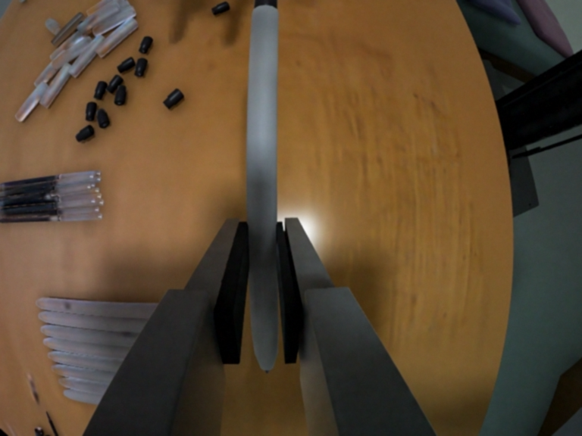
**camera to the grey pen at pixel 267,332 distance pls
No need to be exact.**
8cm

**what depth is the thin rod at pixel 53,177 at
No need to be exact.**
13cm

**In terms of distance from the camera, does the translucent pen barrel at pixel 64,333 exceed the spot at pixel 226,253? Answer yes or no.**
Yes

**What's the range from the camera to the short translucent cylinder at pixel 85,28? No need to be exact.**
13cm

**Find the distance between the spot at pixel 23,206 and the camera. No need to be exact.**
13cm

**How far from the spot at pixel 98,179 is the translucent pen barrel at pixel 64,333? No need to be exact.**
10cm

**The spot at pixel 98,179 is how far from the camera? No need to be exact.**
13cm

**For this image, determine the depth of the spot at pixel 494,50. No need to be exact.**
75cm

